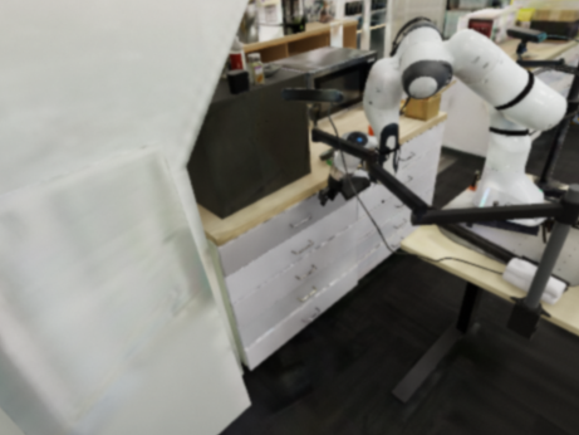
### How far into the scene is point (241, 82), counting from the camera? Use cm.
120

### From the camera, how far is the drawer at (248, 247)? Use cm.
139

### If I'm looking through this camera, how far away is point (250, 198)? Use cm.
141

